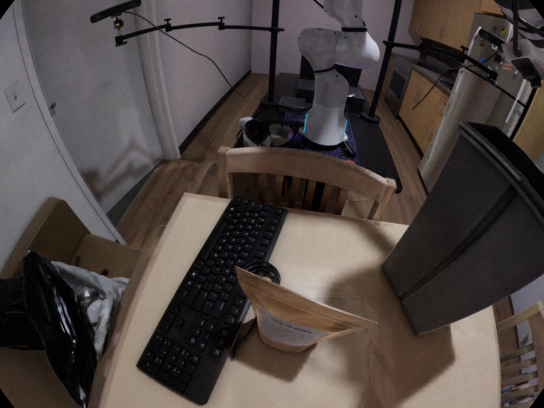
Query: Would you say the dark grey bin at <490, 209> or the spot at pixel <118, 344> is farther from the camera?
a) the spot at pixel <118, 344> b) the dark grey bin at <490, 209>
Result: a)
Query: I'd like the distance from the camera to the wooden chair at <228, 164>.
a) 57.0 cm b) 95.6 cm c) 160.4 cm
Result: a)
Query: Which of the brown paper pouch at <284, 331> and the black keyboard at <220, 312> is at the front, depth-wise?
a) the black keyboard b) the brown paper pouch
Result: b)
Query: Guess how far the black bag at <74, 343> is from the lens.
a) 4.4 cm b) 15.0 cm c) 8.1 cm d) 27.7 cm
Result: d)
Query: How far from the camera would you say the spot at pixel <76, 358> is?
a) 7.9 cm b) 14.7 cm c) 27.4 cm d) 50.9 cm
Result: c)
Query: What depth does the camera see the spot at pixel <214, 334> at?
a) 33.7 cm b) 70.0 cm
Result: a)
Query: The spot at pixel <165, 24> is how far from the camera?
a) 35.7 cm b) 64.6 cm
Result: b)
